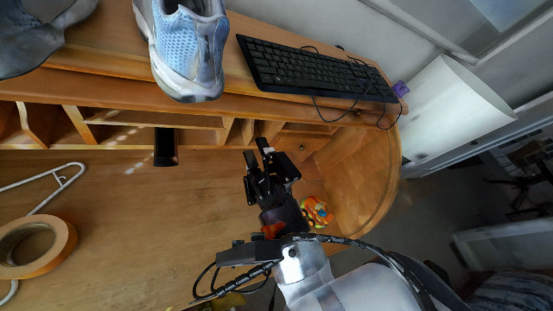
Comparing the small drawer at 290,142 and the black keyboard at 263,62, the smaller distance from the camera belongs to the black keyboard.
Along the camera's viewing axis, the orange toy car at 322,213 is 691 mm out.
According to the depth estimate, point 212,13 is 244 mm from the camera.
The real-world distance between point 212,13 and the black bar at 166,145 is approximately 315 mm.
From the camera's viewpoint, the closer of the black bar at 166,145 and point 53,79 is point 53,79.
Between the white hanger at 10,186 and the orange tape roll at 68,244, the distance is 204 mm.
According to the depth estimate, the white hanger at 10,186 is 429 mm from the camera.
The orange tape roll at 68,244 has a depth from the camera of 402 mm.
